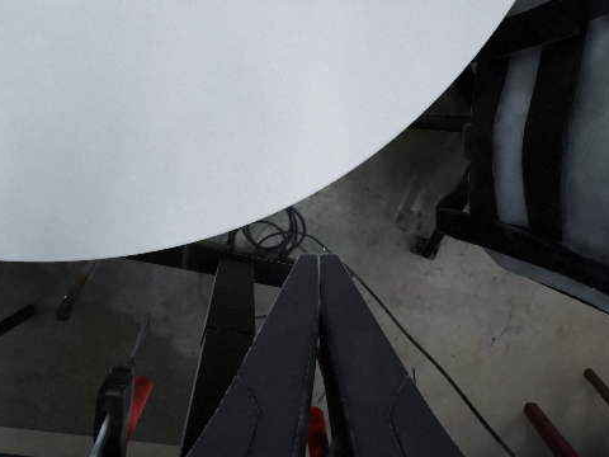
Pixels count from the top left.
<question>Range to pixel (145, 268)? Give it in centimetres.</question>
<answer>About 108.9 centimeters.</answer>
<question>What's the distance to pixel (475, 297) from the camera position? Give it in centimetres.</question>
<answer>About 122.2 centimeters.</answer>
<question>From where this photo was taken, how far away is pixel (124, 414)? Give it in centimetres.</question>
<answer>About 33.7 centimeters.</answer>
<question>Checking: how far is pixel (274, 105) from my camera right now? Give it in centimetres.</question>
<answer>About 34.3 centimeters.</answer>
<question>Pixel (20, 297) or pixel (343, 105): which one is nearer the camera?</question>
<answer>Pixel (343, 105).</answer>
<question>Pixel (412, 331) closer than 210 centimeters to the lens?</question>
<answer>Yep.</answer>
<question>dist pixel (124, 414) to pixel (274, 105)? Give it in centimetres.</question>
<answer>About 27.8 centimeters.</answer>
